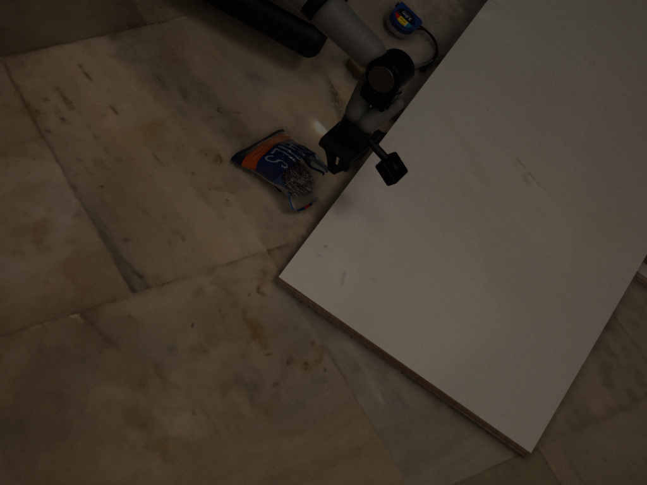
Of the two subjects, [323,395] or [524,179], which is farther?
[524,179]

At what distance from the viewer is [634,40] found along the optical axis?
3339mm

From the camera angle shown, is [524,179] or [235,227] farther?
[524,179]

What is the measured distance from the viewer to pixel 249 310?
280.1cm

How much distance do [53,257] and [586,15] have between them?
121.9cm

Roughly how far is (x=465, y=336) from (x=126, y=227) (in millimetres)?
598

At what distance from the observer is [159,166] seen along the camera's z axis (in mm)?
2899

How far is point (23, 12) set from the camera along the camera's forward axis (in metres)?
2.977

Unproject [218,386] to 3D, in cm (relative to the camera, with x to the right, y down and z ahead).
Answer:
(-16.6, 22.8, 269.7)

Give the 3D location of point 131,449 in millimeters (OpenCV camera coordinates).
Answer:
(-290, 313, 2578)

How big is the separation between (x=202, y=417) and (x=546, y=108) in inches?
37.78

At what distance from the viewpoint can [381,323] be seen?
2850mm

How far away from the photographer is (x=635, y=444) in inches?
115.75

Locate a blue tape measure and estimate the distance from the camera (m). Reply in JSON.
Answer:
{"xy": [399, 25], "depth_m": 3.254}

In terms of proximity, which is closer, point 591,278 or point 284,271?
point 284,271

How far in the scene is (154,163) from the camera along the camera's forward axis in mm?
2898

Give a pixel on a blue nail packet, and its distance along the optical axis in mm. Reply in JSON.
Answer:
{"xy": [264, 159], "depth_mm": 2935}

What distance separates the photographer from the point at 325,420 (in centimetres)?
273.5

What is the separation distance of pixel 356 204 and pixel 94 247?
0.475 metres
